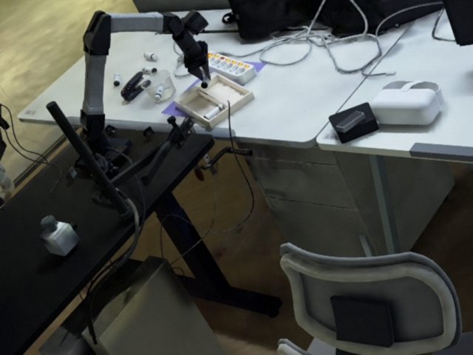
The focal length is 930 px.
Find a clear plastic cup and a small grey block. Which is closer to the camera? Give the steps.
Clear plastic cup: pixel (159, 92), depth ≈ 334.2 cm
Small grey block: pixel (347, 125), depth ≈ 261.3 cm
Depths: 261.3 < 334.2
Closer to the camera: small grey block
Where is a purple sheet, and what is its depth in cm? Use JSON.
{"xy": [172, 109], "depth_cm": 328.6}
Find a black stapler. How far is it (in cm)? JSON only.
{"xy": [131, 86], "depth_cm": 347.6}
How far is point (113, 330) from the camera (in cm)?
286.6
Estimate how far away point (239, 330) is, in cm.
334.1
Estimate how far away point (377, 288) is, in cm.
155.5
